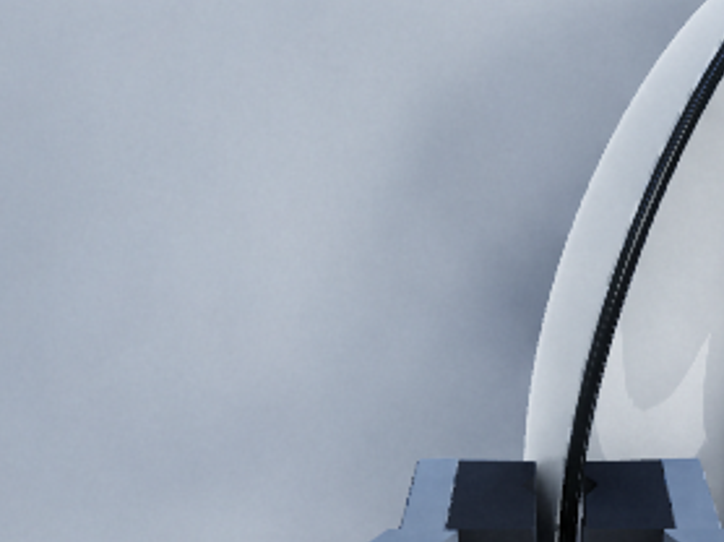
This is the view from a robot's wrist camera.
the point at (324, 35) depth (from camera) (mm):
146
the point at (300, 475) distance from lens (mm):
167
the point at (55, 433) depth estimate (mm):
144
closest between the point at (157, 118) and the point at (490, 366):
point at (157, 118)
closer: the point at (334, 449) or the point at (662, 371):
point at (662, 371)
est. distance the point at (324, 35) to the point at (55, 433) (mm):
85
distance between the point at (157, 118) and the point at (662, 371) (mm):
94
